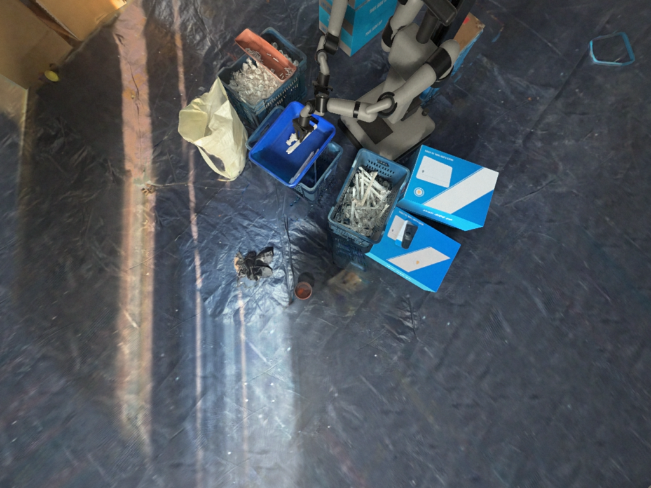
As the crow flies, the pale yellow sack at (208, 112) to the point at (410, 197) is 1.37 metres.
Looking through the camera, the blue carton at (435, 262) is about 1.27 metres away.
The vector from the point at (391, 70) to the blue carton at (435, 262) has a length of 1.08 metres.
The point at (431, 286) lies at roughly 1.25 metres from the camera.
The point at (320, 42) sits 0.90 metres from the camera.
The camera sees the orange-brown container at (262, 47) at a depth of 1.31 metres.
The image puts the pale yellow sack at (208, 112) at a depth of 1.30 metres.
